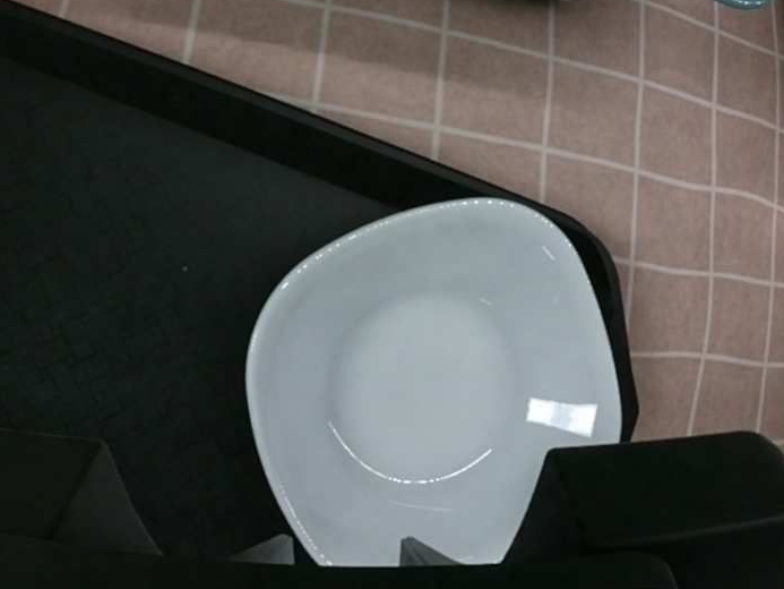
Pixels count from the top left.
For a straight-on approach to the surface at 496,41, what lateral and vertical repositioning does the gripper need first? 0.055m to the right, then 0.086m up
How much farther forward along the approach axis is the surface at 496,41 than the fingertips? 0.173m
